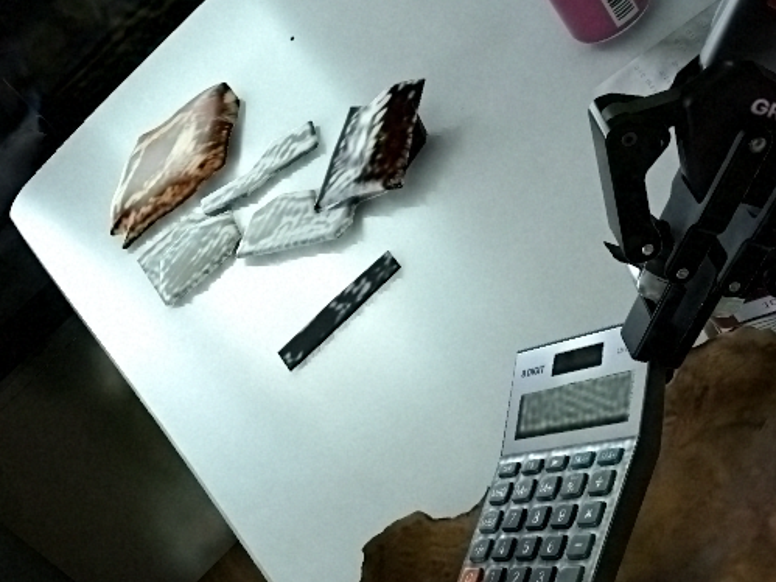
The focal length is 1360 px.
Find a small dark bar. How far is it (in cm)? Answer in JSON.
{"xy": [349, 301], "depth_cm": 96.6}
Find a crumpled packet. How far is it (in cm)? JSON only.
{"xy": [151, 175], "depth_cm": 129.1}
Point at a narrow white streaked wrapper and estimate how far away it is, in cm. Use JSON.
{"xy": [243, 185], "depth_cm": 118.3}
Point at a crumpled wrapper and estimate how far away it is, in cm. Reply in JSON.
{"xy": [397, 134], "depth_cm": 102.5}
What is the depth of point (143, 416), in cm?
203.9
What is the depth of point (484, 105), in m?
1.024
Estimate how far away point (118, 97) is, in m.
1.548
